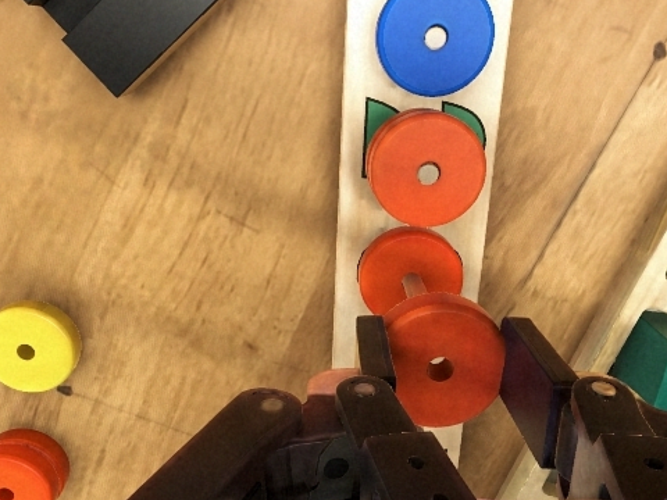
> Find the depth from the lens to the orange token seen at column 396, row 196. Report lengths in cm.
20 cm
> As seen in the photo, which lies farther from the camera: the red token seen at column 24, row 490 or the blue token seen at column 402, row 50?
The red token
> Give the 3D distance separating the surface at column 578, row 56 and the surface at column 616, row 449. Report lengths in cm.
16 cm
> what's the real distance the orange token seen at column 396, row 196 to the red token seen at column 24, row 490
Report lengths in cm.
19 cm
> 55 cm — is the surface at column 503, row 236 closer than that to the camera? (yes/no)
Yes
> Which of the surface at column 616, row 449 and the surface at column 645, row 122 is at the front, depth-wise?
The surface at column 616, row 449
